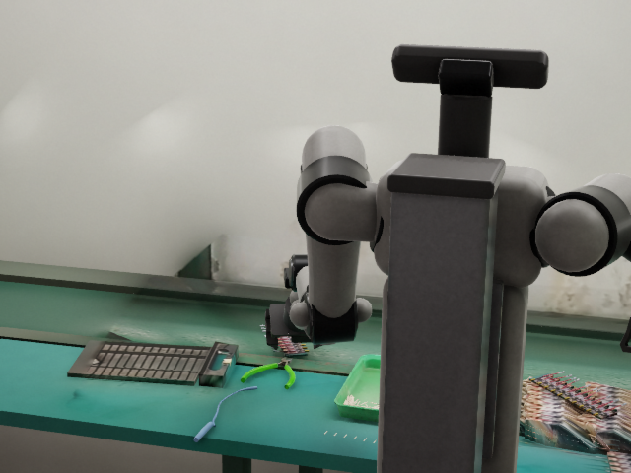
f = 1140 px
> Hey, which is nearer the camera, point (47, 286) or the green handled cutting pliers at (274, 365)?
The green handled cutting pliers at (274, 365)
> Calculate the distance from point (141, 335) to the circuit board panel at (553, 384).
0.81 metres
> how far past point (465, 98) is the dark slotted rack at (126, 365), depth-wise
0.70 metres
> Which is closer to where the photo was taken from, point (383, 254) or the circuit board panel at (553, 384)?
Point (383, 254)
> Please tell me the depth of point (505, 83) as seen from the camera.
1.31 metres
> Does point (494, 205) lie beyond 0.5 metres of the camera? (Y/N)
Y
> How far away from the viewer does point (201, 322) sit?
2.27 metres
